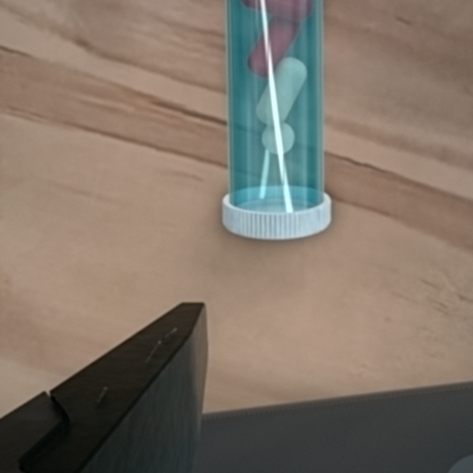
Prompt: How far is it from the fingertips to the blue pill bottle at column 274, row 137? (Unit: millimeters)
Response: 62 mm

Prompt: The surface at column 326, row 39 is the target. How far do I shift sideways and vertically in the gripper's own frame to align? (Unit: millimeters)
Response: left 3 mm; up 37 mm

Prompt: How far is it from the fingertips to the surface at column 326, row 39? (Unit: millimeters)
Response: 90 mm

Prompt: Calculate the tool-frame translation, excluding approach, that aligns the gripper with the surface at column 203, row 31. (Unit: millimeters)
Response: left 34 mm; up 39 mm

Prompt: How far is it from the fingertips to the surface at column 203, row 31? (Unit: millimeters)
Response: 97 mm

